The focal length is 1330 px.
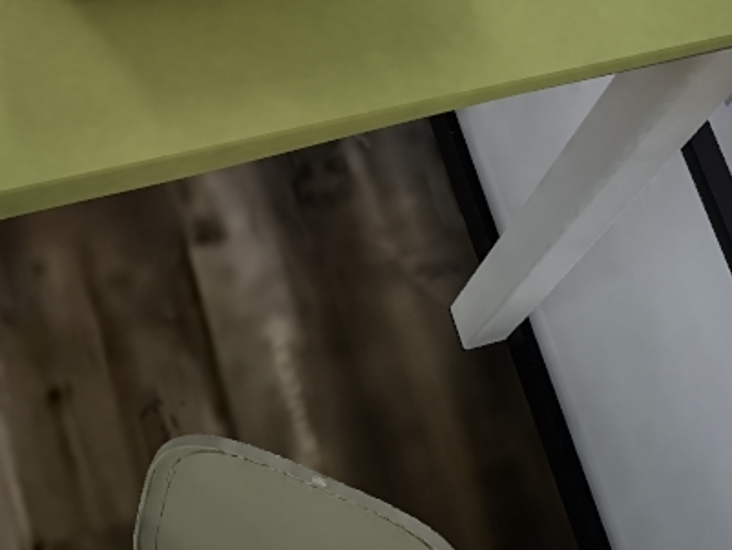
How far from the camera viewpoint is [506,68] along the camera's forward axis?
0.635 m

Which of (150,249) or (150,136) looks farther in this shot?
(150,249)

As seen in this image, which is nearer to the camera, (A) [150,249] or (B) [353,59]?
(B) [353,59]

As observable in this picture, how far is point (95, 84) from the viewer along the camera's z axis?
604mm

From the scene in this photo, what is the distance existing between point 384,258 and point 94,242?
305mm

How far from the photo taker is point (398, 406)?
1368 mm

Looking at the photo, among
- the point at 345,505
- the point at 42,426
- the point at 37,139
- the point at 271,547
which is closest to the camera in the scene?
the point at 37,139

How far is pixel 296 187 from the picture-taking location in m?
1.432

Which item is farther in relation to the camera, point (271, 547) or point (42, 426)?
point (42, 426)

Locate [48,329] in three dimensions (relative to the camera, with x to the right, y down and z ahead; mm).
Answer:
(-321, 55, 1344)

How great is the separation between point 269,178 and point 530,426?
382 millimetres

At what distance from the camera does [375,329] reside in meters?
1.391

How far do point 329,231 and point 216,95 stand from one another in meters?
0.811

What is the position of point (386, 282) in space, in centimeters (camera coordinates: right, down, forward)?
(2.1, 0.8, 141.0)

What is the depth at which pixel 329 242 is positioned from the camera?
4.646 ft

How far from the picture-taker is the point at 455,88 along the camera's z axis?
0.628m

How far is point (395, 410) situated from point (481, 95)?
30.14 inches

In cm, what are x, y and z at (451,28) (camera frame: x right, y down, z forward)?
(4.2, -11.9, 63.9)

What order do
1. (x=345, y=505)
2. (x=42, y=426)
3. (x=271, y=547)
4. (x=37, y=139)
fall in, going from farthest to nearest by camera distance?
(x=42, y=426) → (x=271, y=547) → (x=345, y=505) → (x=37, y=139)

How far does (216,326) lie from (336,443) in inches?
6.78

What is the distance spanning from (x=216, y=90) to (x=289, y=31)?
4.7cm

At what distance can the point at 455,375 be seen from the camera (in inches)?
54.61

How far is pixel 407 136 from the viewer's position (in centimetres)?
147.0
